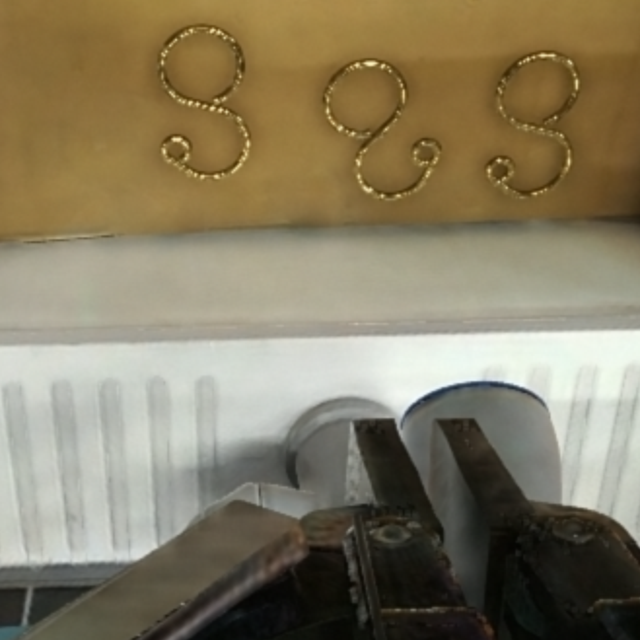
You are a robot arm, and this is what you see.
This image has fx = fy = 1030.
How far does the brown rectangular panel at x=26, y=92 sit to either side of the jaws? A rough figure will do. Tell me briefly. Close to 4 inches left.
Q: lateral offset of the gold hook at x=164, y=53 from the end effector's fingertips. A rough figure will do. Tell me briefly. Maybe 2 inches left.
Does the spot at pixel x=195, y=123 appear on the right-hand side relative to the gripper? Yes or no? No.
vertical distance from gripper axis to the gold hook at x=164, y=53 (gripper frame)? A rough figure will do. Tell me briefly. Around 2 inches up, I think.
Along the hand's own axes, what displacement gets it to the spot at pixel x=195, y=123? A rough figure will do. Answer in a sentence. Move the gripper 2 inches left, 1 inch up and 11 inches forward.
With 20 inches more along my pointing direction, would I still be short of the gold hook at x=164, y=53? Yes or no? No.
